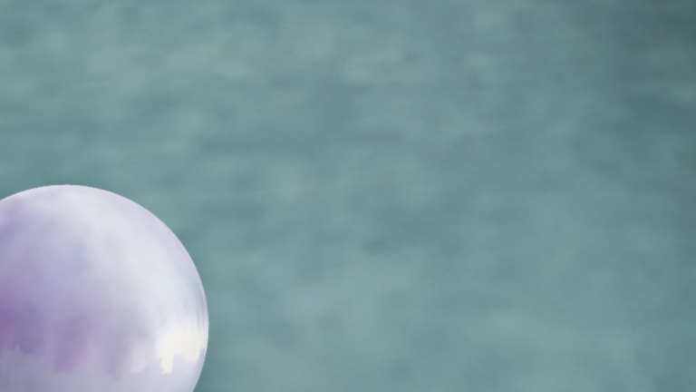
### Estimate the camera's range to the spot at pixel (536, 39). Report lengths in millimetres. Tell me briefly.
Somewhere near 500 millimeters.

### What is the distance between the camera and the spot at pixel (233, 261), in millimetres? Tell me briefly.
421 millimeters, roughly.

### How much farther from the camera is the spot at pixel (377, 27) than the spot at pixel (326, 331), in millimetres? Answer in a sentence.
It's 95 millimeters deeper.

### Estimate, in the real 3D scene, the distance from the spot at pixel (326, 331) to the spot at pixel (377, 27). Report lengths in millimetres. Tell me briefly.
About 128 millimeters apart.

